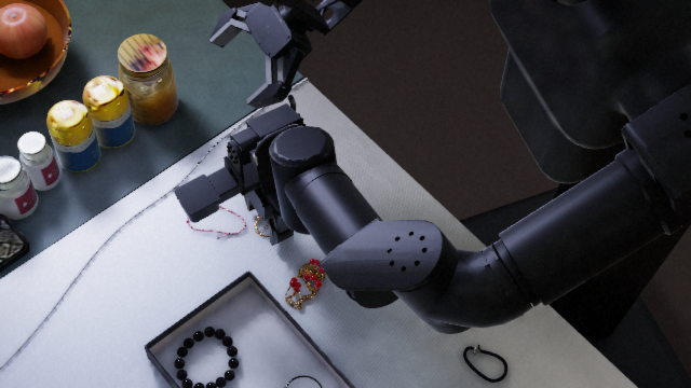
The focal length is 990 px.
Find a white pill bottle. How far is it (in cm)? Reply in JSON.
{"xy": [19, 204], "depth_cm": 139.9}
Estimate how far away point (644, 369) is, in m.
1.95
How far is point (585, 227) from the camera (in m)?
0.93
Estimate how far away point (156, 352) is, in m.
1.33
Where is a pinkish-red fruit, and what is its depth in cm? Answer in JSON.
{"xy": [27, 42], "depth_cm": 145.6}
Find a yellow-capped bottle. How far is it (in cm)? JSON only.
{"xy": [85, 154], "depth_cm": 143.9}
